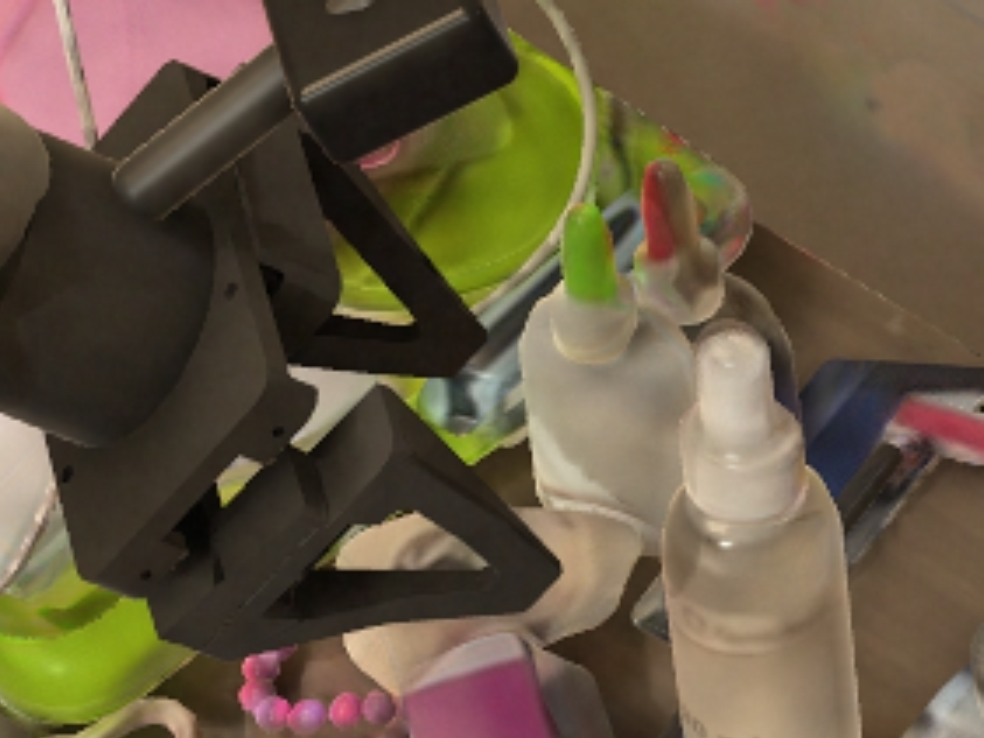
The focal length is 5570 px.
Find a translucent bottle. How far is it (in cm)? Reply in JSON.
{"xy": [758, 652], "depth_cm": 122.8}
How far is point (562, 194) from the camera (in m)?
1.391
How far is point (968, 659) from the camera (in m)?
1.310
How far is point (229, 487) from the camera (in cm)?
135.2
